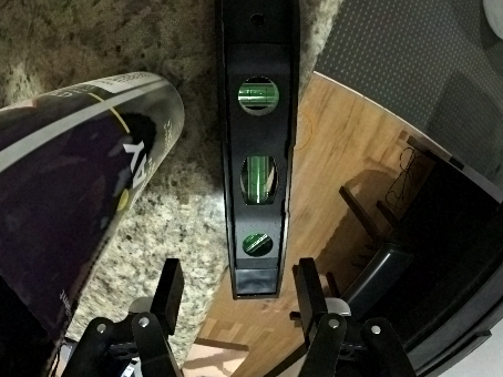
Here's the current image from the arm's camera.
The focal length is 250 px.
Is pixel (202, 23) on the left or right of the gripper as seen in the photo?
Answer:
left
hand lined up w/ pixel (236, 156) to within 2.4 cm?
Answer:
no
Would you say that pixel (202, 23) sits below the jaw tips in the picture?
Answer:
no
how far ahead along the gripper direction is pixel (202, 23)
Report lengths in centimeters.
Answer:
around 4 cm
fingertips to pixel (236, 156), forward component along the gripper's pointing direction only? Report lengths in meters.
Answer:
around 0.02 m
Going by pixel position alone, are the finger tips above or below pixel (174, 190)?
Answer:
below
